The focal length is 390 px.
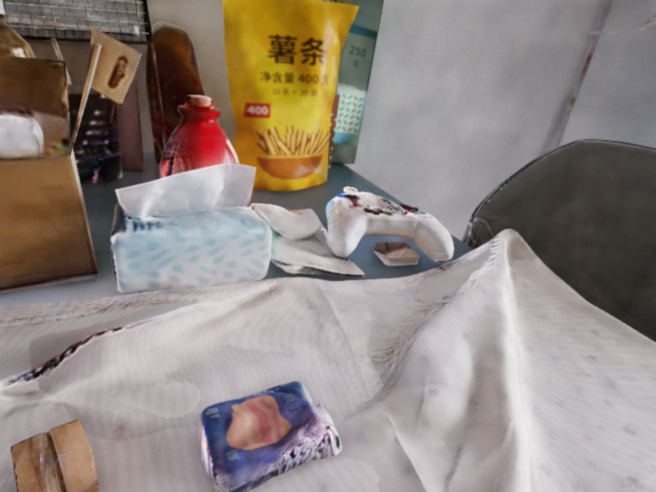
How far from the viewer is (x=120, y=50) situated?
1.110ft

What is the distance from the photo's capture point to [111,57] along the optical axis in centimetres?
33.7

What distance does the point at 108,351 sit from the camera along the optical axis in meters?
0.262

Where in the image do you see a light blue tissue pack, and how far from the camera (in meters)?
(164,233), 0.339 meters

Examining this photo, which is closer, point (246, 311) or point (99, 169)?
point (246, 311)

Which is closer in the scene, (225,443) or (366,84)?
(225,443)

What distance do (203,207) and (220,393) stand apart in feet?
0.638

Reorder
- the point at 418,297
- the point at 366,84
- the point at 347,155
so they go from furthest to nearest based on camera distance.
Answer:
the point at 347,155 > the point at 366,84 > the point at 418,297

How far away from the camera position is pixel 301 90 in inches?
24.31

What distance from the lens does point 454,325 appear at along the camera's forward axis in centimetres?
33.2

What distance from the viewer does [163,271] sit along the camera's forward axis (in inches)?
13.68

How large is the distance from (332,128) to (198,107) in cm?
35.5

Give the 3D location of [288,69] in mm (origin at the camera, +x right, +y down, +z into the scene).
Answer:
(-61, -273, 604)

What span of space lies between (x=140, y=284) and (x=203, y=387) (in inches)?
5.11

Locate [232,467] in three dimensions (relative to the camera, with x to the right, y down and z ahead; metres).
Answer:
(-0.049, 0.114, 0.201)

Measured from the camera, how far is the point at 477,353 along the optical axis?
31.5 centimetres

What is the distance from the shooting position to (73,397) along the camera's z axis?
0.807ft

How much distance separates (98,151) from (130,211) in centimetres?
29.8

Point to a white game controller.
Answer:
(356,206)
